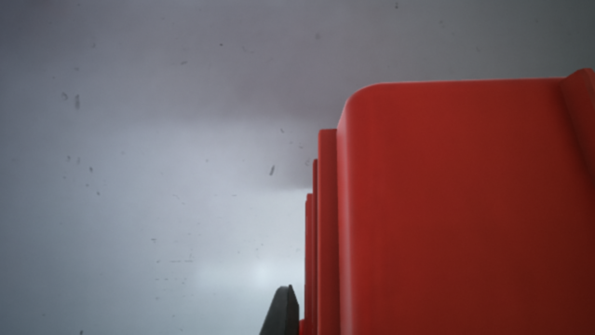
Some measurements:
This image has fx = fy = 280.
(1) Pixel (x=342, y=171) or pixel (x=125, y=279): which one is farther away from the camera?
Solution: Pixel (x=125, y=279) is deeper.
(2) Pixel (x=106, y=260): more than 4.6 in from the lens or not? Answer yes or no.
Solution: Yes
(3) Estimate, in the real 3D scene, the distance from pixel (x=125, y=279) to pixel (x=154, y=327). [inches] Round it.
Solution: They're about 2 in apart.
